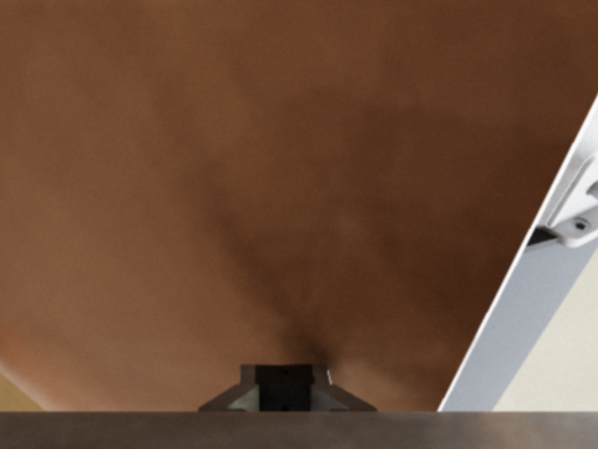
- camera range to the spot at column 46, row 85: 8.3 in
- the spot at column 303, row 51 observed depth: 5.5 in
- real distance the spot at column 46, row 85 to the spot at column 166, row 334: 4.8 in
- the spot at column 267, row 228 camera range: 7.4 in
